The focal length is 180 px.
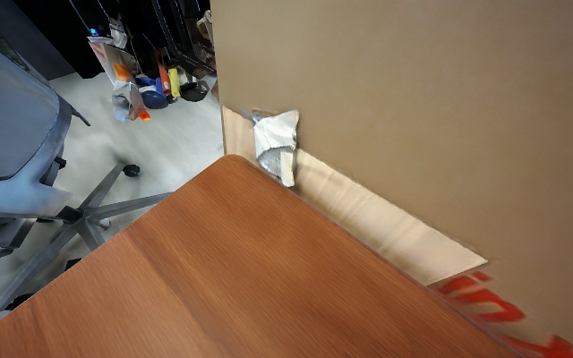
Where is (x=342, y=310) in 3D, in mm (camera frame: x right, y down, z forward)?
(33, 76, 105)

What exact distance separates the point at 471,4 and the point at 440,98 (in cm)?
3.0

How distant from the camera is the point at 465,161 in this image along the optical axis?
0.083 m

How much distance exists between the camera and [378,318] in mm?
103

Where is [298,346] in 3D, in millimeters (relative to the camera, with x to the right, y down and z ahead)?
(6, 89, 96)

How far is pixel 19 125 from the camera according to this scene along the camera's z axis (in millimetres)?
389

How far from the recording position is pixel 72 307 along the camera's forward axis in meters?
0.103

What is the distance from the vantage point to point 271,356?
0.094m

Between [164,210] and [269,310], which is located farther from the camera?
[164,210]

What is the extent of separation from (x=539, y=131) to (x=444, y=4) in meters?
0.057

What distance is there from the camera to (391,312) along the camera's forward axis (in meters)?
0.105

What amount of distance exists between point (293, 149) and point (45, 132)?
0.656 m

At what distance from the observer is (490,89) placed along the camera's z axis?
0.224 ft

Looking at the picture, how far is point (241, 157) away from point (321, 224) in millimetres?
93

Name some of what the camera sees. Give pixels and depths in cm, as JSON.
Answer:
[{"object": "grey chair", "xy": [30, 139], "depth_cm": 40.1}, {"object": "crumpled silvery wrapper", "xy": [278, 141], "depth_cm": 14.2}]

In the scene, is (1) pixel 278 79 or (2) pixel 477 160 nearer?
(2) pixel 477 160

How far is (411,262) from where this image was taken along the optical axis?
0.128m

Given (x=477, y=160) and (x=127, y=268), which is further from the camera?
(x=127, y=268)
